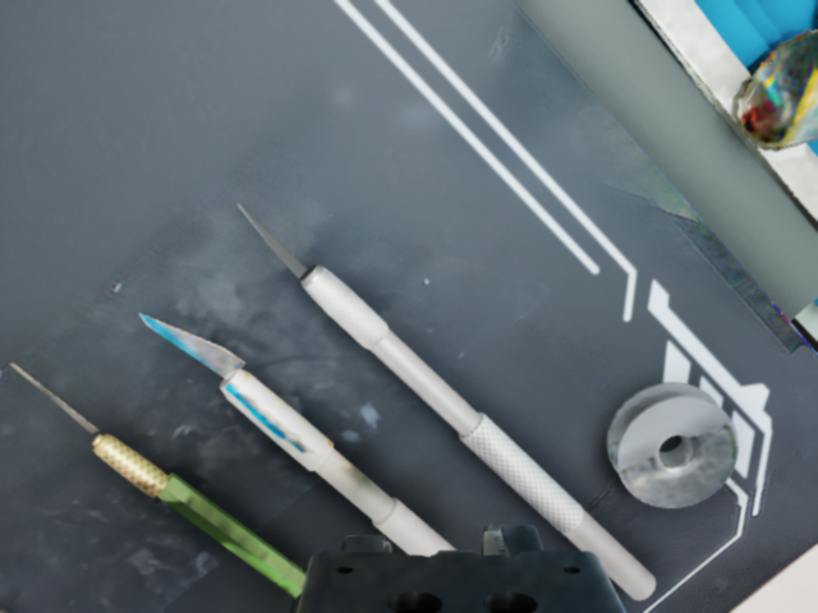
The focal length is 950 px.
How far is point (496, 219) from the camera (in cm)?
21.0
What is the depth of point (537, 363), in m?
0.223
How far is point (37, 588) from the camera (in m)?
0.231
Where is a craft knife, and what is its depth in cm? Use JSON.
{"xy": [422, 542], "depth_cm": 22.8}
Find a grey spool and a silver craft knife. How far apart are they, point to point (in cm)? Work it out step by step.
Grey spool: pixel (681, 413), depth ≈ 22.1 cm
Silver craft knife: pixel (363, 325), depth ≈ 20.7 cm
Offset across the image ≈ 7.6 cm
Depth offset = 22.1 - 20.7 = 1.4 cm
Straight-line distance = √(offset across the image² + depth offset²) = √(7.6² + 1.4²) = 7.7 cm
